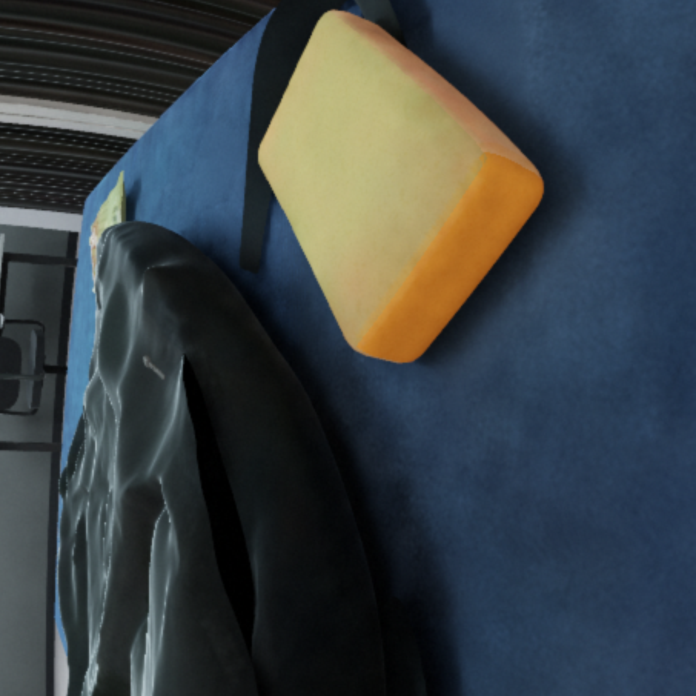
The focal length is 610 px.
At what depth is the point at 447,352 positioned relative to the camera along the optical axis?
0.173 m

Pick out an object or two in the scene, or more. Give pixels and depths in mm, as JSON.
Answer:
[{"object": "black backpack", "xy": [200, 590], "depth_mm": 146}, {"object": "yellow block", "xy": [358, 162], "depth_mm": 170}]

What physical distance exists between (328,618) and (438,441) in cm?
5.8

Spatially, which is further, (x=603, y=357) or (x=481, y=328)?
(x=481, y=328)

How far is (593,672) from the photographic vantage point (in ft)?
0.379

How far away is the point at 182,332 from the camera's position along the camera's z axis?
204 mm

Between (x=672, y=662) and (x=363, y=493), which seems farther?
(x=363, y=493)

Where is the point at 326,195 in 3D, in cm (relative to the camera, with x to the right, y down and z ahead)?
(-0.5, -4.6, 18.3)

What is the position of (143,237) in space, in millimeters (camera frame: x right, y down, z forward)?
(-96, -56, 282)

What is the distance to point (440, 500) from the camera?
0.167 metres

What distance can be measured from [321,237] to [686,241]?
4.07 inches

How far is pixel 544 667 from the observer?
4.97 inches

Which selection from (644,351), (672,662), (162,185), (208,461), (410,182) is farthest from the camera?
(162,185)

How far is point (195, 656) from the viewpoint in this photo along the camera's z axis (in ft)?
0.455

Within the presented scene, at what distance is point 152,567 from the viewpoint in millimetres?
173

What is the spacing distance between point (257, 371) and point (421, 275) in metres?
0.068

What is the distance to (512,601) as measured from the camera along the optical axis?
0.139m

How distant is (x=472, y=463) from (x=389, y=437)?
1.44 inches
